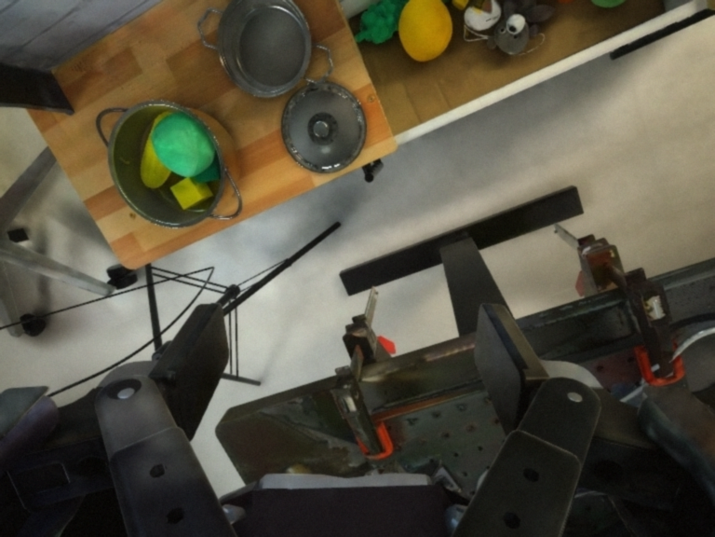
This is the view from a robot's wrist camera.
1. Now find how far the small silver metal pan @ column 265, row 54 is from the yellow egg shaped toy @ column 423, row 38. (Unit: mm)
177 mm.
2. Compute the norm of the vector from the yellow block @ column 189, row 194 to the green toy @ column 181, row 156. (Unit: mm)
69 mm.
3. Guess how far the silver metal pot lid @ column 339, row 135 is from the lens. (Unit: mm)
475 mm.
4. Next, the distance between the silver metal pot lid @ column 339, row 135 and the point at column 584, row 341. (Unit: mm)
326 mm.
